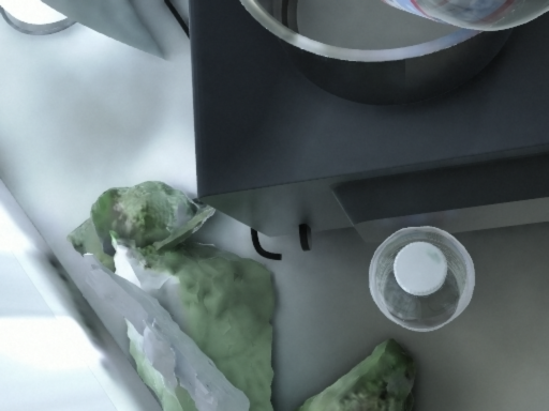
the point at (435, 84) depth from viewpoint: 11.1 in
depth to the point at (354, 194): 13.4 in
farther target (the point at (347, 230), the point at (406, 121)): the point at (347, 230)
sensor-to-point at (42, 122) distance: 24.4 in
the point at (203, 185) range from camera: 13.2 in
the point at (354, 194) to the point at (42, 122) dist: 16.4 in
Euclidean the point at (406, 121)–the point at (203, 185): 4.8 in
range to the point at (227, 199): 13.7 in
